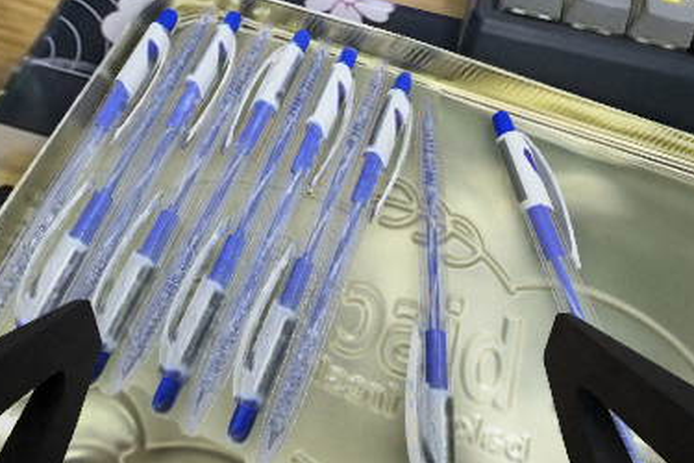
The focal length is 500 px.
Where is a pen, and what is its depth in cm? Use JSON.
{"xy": [567, 284], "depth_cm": 15.6}
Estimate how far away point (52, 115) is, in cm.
18.7
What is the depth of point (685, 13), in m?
0.179
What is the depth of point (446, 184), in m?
0.179
